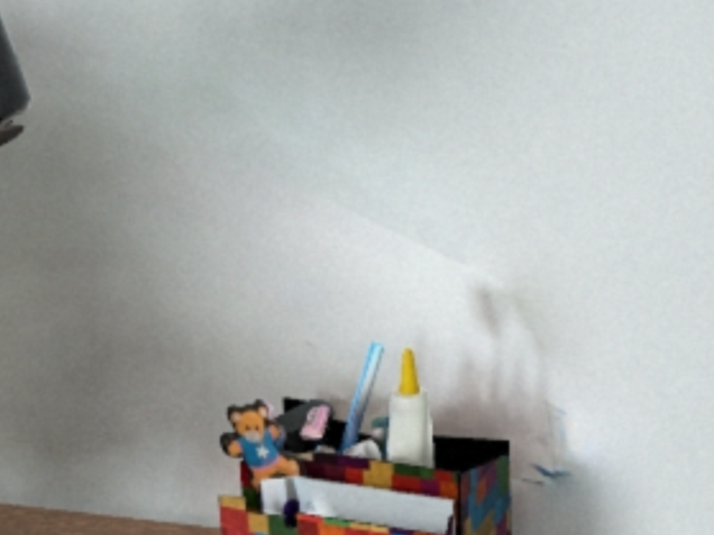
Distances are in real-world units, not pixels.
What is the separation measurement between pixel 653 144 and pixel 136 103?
0.359 meters

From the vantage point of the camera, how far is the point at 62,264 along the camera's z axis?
328.7cm

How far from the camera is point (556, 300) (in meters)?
3.169

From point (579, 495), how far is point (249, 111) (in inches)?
13.30

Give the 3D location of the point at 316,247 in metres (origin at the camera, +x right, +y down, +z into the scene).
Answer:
(-0.027, -0.014, 3.215)

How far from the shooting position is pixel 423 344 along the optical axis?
3.214 metres

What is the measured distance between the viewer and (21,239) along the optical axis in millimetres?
3290

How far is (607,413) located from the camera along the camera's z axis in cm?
318.6

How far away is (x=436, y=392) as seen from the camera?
3.224 m

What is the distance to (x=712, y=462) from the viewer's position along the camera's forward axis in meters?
3.173

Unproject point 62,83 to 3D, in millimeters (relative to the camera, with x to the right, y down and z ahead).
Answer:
(-198, -124, 3235)

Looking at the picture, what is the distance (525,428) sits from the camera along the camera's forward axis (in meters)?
3.211

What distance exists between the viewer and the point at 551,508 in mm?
3227

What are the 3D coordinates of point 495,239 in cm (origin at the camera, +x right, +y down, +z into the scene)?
(9.1, -1.8, 316.7)
